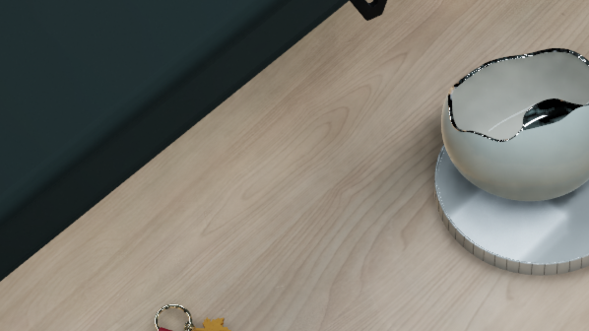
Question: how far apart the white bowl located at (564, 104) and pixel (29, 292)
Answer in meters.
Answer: A straight line from the white bowl located at (564, 104) to pixel (29, 292) would be 0.45 m long.

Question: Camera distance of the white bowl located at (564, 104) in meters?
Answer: Along the camera's viewing axis, the white bowl located at (564, 104) is 2.66 m out.

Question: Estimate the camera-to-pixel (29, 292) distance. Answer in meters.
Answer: The camera sees pixel (29, 292) at a depth of 2.71 m.

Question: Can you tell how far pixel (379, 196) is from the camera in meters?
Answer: Relative to the camera, pixel (379, 196) sits at a depth of 2.76 m.

